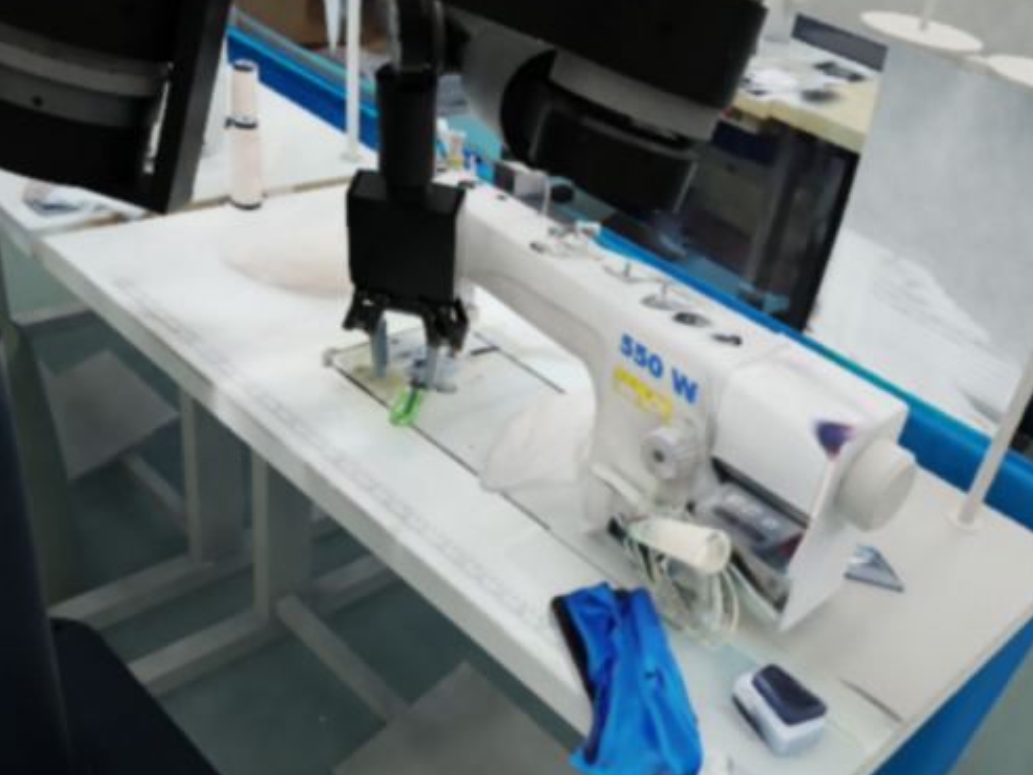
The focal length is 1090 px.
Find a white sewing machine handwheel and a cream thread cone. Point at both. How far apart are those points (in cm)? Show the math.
White sewing machine handwheel: at (889, 482), depth ~ 82.5 cm
Cream thread cone: at (704, 551), depth ~ 86.1 cm
Gap across the image ~ 14.7 cm
Depth gap = 86.1 - 82.5 = 3.6 cm
Distance = sqrt(gap across the image**2 + depth gap**2) = sqrt(14.7**2 + 3.6**2) = 15.1 cm
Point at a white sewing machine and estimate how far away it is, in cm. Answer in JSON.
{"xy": [668, 337], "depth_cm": 89.7}
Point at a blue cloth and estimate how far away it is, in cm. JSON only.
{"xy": [630, 748], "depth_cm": 79.3}
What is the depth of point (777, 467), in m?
0.86
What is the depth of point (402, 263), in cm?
94.2
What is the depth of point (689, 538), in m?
0.87
